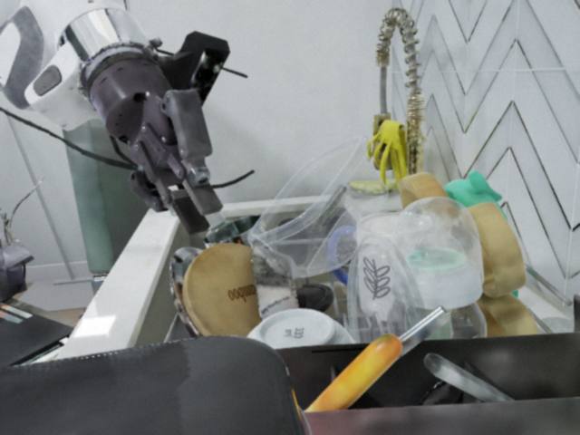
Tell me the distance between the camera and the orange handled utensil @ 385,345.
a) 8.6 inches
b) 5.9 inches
a) 8.6 inches
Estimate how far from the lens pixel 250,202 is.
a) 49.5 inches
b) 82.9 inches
a) 49.5 inches
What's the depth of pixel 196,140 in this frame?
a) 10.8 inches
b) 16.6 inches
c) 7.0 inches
b) 16.6 inches
